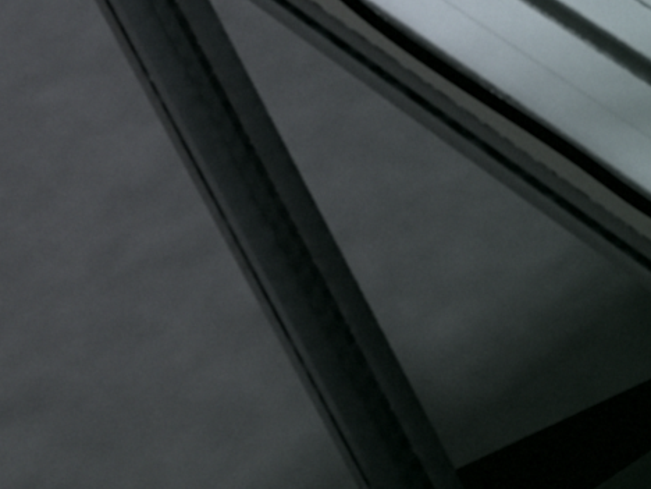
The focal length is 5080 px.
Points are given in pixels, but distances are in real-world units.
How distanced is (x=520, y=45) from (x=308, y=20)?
0.640ft

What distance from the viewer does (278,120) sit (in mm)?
3218

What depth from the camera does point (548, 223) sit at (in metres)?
3.038

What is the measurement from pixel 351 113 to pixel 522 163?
1.267 m

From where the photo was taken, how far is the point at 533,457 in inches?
108.81

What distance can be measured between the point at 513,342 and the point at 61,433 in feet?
0.961

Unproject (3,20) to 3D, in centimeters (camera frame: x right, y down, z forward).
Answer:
(-21.7, -15.1, 342.2)

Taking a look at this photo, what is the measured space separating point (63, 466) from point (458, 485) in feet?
1.748

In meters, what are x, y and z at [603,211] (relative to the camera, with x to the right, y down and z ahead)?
(0.102, -0.012, 1.878)

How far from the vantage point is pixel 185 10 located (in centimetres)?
236.3

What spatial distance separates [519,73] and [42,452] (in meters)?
1.203

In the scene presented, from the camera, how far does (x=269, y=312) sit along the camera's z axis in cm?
249.4

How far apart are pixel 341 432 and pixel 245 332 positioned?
1.750 feet

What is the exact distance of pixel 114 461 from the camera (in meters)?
3.031

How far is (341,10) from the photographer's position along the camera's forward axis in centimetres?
201.2

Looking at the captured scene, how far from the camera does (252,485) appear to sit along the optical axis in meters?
2.966

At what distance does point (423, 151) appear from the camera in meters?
3.137

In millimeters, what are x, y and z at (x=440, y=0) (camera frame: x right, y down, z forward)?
(44, -94, 1955)
